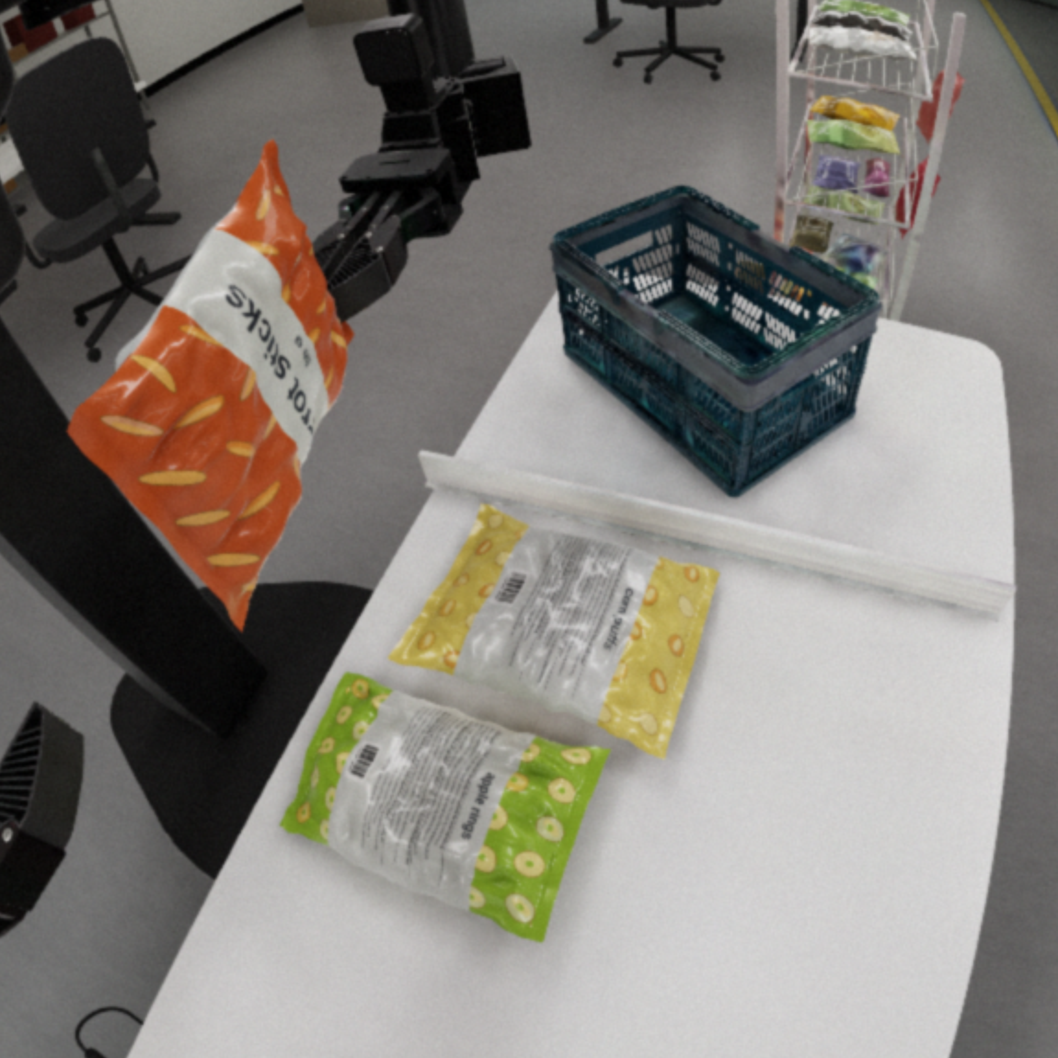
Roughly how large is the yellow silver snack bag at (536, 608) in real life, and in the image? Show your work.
Actual span ≈ 23.6 cm
Edges: (445, 576), (692, 665)
Span in the image = sqrt((692 - 445)^2 + (665 - 576)^2) = 263 px
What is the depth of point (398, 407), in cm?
197.0
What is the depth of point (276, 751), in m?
1.086
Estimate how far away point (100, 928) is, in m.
1.167
